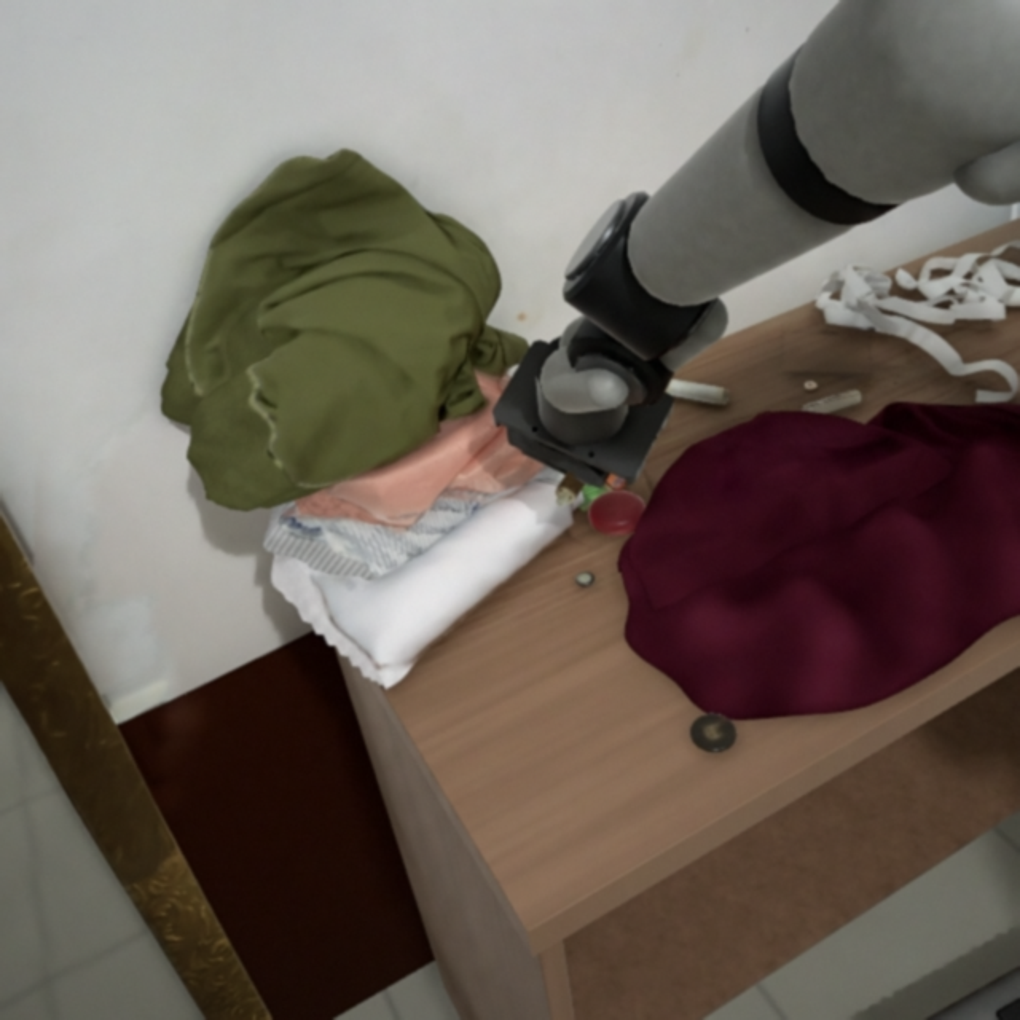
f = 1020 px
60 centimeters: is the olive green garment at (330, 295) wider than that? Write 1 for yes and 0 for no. 0
